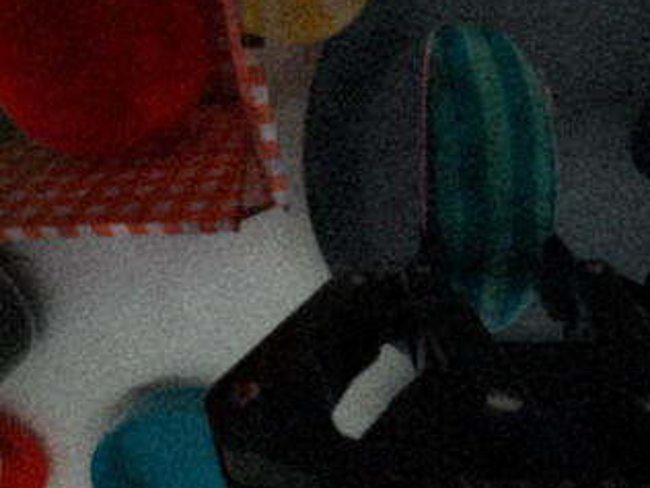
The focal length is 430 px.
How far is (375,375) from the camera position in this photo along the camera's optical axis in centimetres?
28.0

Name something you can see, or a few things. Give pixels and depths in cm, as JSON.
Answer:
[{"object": "plush watermelon slice", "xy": [472, 206], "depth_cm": 13.2}, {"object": "red plush tomato", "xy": [124, 33], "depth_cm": 14.3}]

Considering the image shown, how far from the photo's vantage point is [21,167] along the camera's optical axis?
0.599 ft

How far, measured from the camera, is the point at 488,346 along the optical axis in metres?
0.082

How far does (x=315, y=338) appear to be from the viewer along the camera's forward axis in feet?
0.326

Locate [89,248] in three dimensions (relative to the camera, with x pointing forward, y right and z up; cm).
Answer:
(26.5, -12.5, -0.2)

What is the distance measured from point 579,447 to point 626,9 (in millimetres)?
208

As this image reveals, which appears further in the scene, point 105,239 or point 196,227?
point 105,239

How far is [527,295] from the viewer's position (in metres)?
0.147

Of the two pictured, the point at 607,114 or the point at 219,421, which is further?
the point at 607,114

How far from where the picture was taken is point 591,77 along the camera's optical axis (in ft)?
0.623

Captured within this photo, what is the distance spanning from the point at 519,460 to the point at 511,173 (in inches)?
3.48

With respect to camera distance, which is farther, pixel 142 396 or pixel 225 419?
pixel 142 396

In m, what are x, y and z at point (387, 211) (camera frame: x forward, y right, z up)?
(0.230, 0.038, 0.018)

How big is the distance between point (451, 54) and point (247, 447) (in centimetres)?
12.6

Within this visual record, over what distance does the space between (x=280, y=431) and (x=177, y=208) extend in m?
0.087

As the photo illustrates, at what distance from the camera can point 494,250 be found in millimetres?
135

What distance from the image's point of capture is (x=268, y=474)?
8.5 cm
